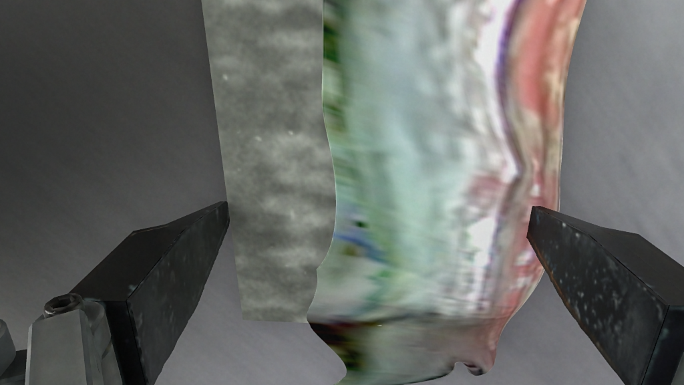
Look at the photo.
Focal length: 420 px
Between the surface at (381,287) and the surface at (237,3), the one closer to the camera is the surface at (237,3).
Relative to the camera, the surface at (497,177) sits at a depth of 11.4 centimeters.
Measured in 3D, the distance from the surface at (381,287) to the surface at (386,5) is 7.8 centimeters.
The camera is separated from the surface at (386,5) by 9.9 centimeters.
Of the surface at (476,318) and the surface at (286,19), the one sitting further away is the surface at (476,318).
